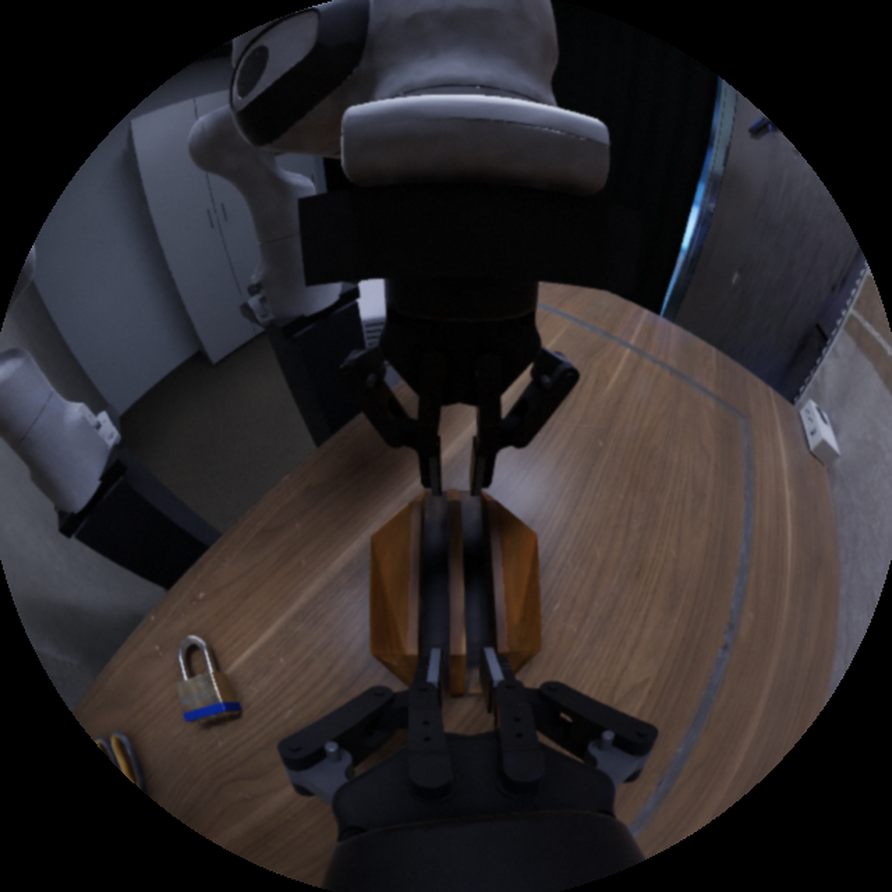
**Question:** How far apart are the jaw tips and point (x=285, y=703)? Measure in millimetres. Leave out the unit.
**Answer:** 156

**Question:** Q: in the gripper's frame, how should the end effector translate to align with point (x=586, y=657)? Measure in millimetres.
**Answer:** right: 101 and down: 37

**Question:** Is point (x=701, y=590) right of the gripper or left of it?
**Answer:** right

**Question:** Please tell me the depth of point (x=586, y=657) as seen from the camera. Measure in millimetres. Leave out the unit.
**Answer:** 193

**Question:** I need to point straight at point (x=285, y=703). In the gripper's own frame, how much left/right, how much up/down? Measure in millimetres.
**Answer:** left: 134 and down: 74

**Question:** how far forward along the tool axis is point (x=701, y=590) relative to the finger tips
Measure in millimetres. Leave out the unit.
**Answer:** 71

